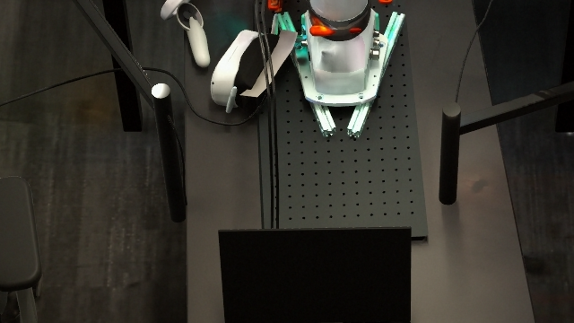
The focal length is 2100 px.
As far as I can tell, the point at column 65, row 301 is 4.8 meters from the camera.
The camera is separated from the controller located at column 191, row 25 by 4.2 meters.
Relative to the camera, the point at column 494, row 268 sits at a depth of 3.9 meters.
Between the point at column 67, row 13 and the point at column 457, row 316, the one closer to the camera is the point at column 457, row 316.
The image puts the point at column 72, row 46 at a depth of 5.2 meters.
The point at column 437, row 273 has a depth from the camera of 3.9 meters.
